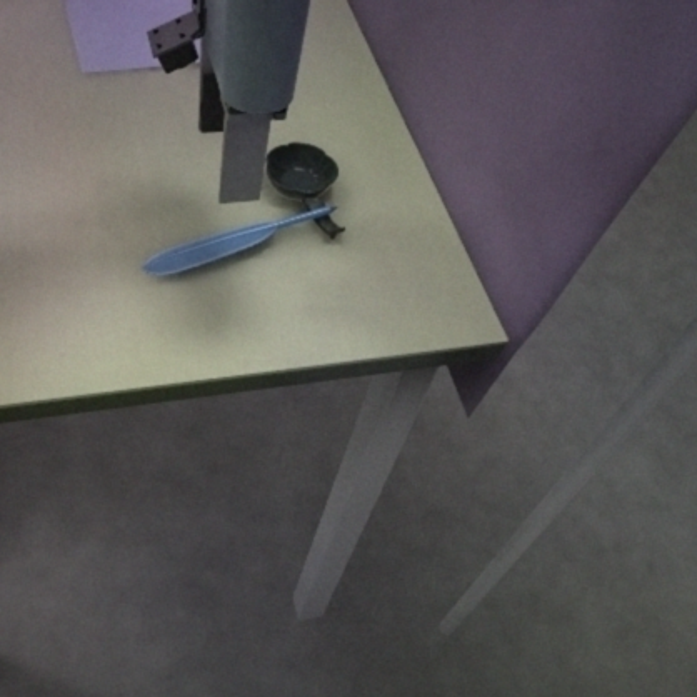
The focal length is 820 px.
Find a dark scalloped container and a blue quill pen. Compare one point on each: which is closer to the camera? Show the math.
Dark scalloped container: at (305, 162), depth ≈ 76.4 cm
Blue quill pen: at (160, 265), depth ≈ 68.2 cm
Compare the depths: 68.2 < 76.4
Closer to the camera: blue quill pen
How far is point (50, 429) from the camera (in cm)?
143.3
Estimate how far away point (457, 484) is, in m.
1.439
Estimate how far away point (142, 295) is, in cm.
66.7
